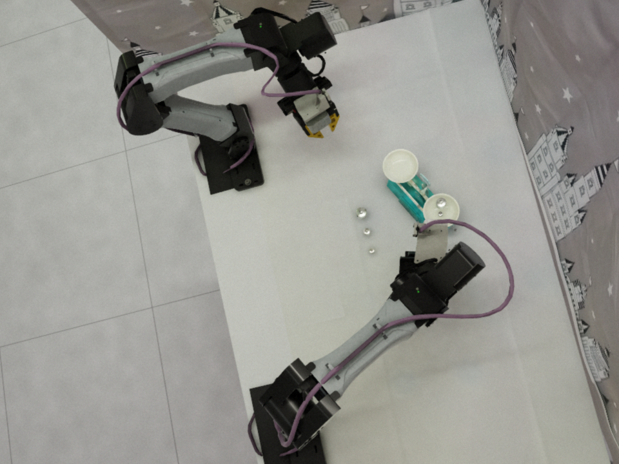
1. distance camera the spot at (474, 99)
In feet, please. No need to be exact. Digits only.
4
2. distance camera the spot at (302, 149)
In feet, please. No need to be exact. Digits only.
5
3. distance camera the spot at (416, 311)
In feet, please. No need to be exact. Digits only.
3
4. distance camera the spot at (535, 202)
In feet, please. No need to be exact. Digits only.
4
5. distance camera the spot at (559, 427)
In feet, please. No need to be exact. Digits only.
4
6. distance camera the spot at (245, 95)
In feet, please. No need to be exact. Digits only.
5
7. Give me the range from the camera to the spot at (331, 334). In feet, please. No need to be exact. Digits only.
4
